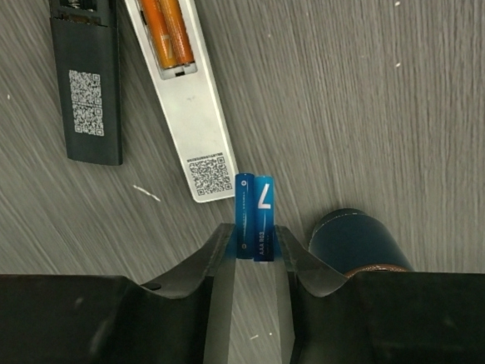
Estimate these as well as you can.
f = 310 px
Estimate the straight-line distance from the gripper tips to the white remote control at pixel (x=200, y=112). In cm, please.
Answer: 9.1
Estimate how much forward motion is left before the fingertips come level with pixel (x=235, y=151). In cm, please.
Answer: 9.0
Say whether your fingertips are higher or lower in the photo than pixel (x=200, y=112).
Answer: lower
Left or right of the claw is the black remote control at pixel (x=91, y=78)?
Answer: left
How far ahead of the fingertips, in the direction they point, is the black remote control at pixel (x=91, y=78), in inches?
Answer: 3.9
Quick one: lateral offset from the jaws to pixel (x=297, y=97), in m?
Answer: right 0.028
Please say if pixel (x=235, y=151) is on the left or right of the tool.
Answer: left
